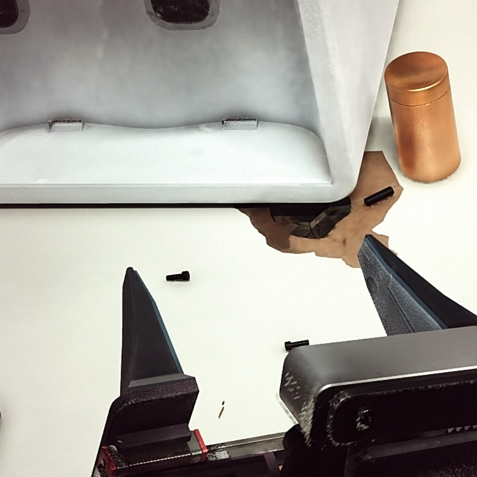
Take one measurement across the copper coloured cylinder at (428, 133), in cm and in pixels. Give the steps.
Actual size ≈ 3.3 cm
Endpoints: (395, 139), (457, 129)
Size in the image = √((457 − 395)² + (139 − 129)²) = 63 px
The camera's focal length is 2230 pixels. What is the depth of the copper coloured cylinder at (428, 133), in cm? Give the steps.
Distance from the camera = focal length × actual size ÷ size in the image = 2230 × 3.3 ÷ 63 = 116.8 cm
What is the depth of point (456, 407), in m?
0.66
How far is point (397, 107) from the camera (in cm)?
115.8
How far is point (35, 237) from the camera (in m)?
1.21
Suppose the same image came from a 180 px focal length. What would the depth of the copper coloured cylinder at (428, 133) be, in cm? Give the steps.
Distance from the camera = focal length × actual size ÷ size in the image = 180 × 3.3 ÷ 63 = 9.4 cm
